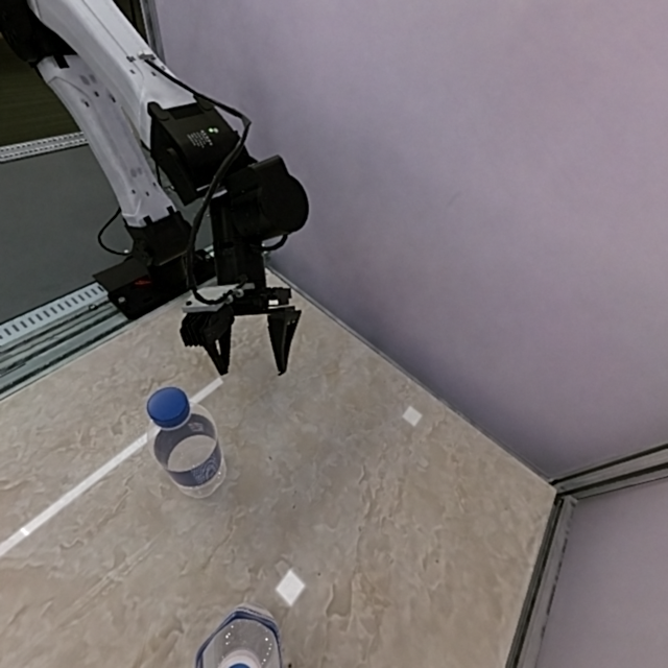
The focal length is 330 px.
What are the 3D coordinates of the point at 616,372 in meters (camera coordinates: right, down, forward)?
(0.359, 0.048, 0.417)

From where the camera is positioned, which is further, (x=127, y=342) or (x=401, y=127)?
(x=127, y=342)

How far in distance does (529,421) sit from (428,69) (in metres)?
0.525

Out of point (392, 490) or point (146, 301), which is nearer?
point (392, 490)

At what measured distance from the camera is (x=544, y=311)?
1.416ft

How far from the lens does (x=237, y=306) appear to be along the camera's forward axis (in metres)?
0.359

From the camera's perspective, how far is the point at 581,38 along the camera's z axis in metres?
0.282

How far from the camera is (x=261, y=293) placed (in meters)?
0.354

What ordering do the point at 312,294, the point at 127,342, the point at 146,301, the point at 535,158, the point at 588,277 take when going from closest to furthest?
the point at 535,158, the point at 588,277, the point at 127,342, the point at 146,301, the point at 312,294

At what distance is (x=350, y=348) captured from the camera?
2.024 feet

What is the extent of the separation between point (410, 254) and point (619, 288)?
258 mm

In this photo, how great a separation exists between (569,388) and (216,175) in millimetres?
520

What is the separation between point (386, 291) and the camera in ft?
1.929

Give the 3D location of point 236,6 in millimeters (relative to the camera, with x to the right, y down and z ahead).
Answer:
(-139, -464, 465)

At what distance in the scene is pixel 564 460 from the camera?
549mm

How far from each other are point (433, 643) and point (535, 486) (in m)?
0.274

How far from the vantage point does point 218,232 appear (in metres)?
0.360
